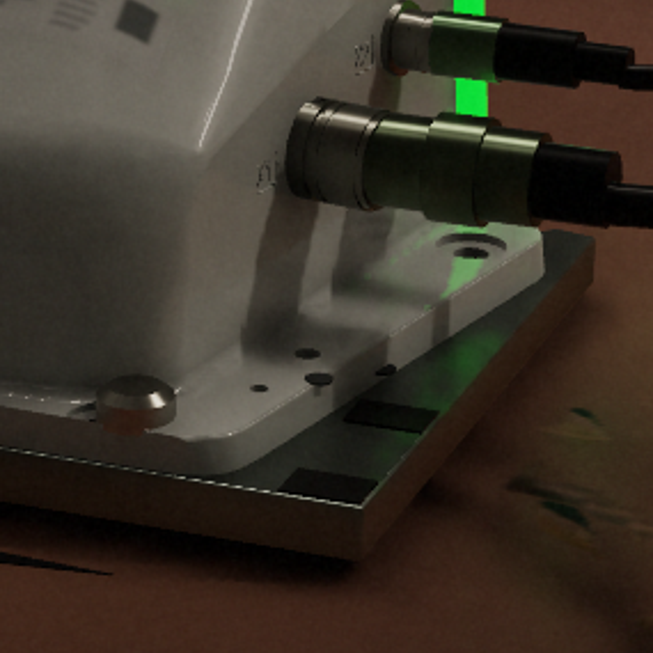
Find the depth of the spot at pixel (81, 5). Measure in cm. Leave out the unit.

81.3

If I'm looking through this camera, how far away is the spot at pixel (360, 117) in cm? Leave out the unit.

82.7

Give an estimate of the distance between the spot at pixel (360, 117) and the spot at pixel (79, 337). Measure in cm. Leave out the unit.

8.1

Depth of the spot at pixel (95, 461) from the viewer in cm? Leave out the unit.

79.7

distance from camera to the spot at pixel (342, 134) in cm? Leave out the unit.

82.5

